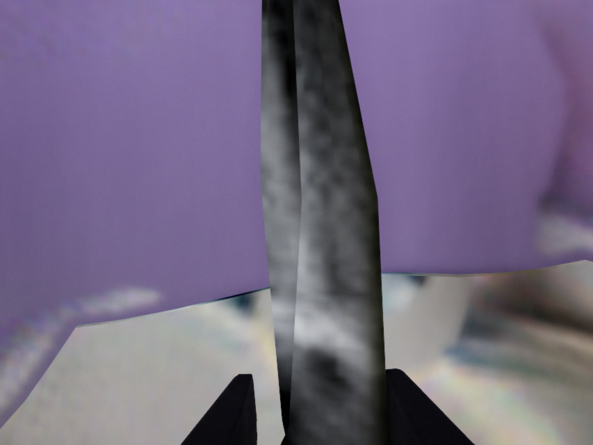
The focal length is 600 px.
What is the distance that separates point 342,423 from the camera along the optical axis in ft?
0.360

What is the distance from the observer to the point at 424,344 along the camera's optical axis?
0.171 meters

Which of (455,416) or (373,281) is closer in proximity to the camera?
(373,281)

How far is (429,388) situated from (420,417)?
8.7 centimetres

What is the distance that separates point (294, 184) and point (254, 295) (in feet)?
0.241

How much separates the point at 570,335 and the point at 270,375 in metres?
0.089

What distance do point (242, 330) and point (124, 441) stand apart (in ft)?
0.163

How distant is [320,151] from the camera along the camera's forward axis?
102mm

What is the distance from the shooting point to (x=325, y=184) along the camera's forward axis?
0.103m

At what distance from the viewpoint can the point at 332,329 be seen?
0.350 feet

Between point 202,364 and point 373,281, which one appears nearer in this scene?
point 373,281

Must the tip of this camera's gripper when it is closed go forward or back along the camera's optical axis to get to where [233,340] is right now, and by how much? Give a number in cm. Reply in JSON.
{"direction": "forward", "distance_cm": 5.9}

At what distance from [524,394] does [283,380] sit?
92 millimetres

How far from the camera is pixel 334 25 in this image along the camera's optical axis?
98 mm

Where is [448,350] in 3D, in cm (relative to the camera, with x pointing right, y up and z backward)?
(4.4, -3.7, -17.1)

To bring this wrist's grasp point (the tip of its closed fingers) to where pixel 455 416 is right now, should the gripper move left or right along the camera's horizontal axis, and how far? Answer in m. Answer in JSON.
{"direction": "right", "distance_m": 0.042}

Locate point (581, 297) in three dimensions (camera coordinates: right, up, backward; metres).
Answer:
(0.084, -0.022, -0.173)

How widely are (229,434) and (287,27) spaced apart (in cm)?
6.6

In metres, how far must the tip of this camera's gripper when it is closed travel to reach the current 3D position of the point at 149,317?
0.075

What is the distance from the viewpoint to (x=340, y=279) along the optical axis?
10.5 cm

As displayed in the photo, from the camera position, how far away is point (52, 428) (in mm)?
179

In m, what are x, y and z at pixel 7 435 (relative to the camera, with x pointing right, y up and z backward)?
(-0.085, -0.063, -0.179)

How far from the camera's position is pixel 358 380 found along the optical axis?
108mm

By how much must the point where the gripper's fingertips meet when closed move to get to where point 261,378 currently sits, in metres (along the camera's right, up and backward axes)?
(-0.015, -0.012, -0.060)

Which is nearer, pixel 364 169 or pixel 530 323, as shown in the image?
pixel 364 169
